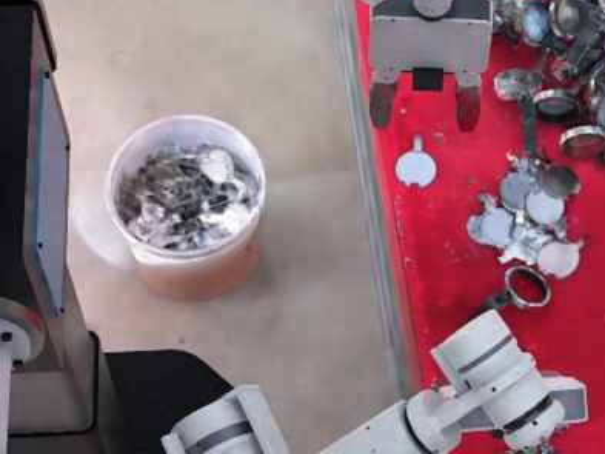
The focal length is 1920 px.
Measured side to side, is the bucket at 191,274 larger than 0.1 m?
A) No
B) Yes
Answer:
B) Yes
